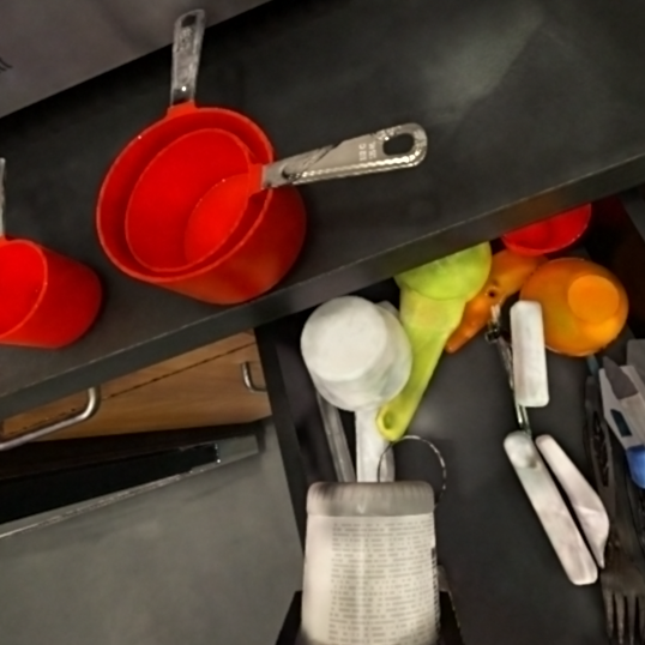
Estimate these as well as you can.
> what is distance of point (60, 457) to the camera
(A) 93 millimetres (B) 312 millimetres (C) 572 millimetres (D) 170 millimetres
C
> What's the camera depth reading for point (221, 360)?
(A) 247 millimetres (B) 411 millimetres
B
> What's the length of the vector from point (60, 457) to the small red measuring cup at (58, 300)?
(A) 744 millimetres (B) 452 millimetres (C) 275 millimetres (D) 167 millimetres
B
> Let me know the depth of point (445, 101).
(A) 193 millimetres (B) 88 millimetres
A
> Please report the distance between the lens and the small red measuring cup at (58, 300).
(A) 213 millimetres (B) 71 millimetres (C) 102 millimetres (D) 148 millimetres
A
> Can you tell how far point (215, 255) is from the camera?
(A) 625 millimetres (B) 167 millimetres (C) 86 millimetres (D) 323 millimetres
B
